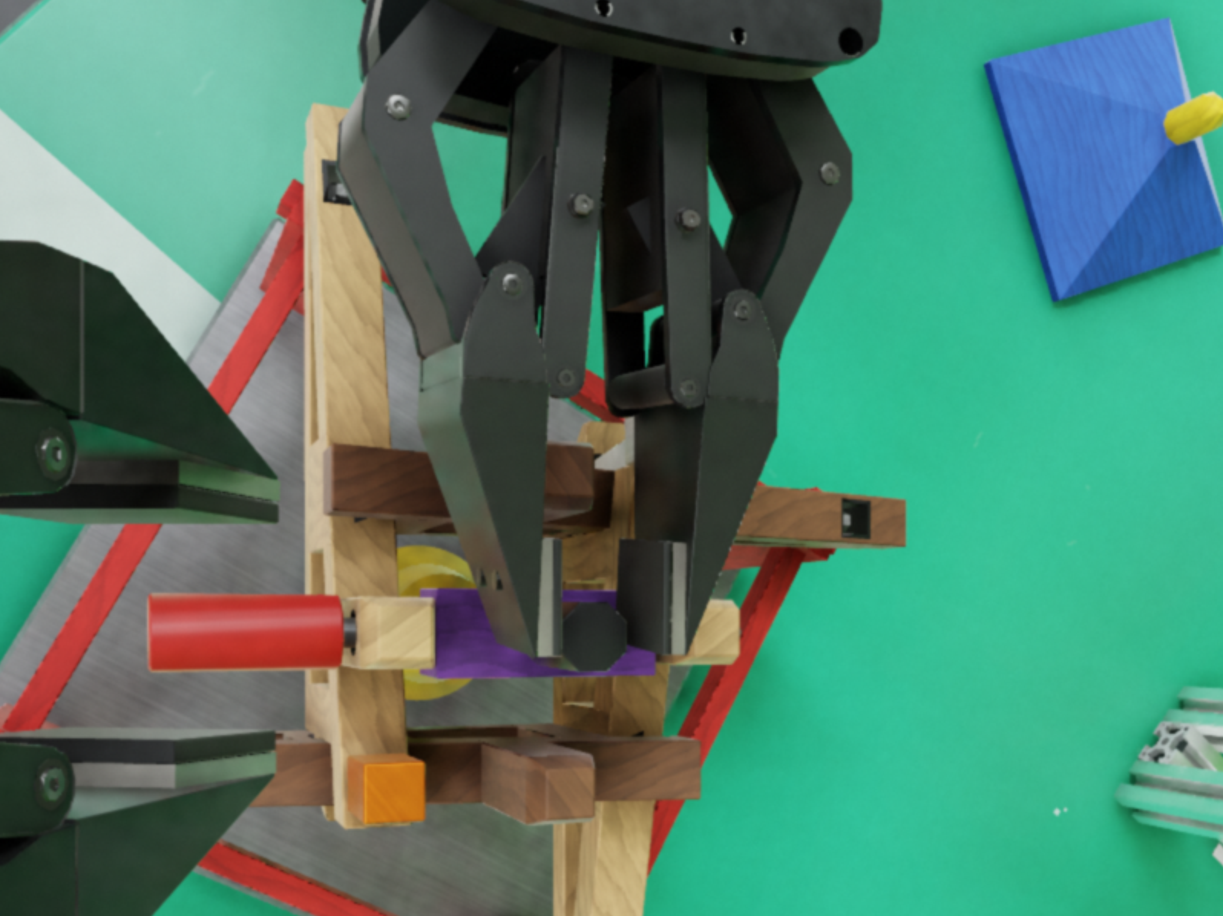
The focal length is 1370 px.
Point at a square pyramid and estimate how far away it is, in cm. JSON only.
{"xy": [1124, 127], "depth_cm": 52.9}
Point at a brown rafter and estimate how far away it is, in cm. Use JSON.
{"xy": [515, 788], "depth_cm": 28.4}
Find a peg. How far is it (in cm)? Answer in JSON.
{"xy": [399, 792], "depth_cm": 26.9}
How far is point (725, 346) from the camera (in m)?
0.24
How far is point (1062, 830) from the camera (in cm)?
56.3
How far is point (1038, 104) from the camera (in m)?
0.53
